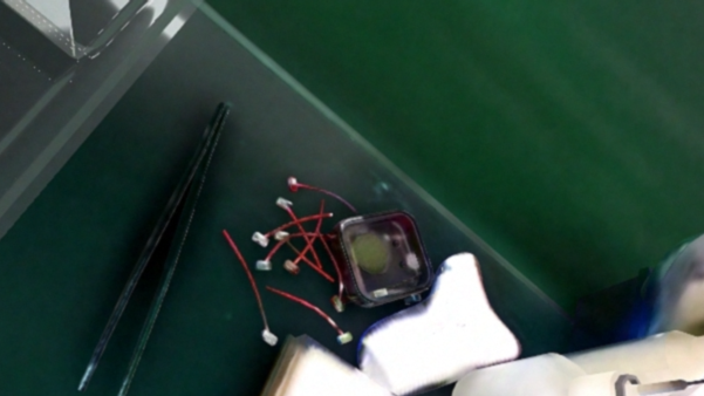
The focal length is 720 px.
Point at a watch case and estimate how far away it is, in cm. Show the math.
Location: (390, 265)
Edge pixels: (366, 214), (391, 300)
Apparent size = √((391 - 366)² + (300 - 214)²) = 90 px
Physical size ≈ 3.7 cm
Distance from the camera = focal length · physical size / apparent size = 720 · 3.7 / 90 = 29.6 cm
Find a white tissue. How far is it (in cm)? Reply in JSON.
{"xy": [445, 323], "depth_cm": 31.0}
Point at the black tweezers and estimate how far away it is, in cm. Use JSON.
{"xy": [211, 131], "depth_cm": 26.4}
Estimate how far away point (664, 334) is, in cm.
28.4
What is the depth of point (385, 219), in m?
0.31
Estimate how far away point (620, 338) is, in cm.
34.0
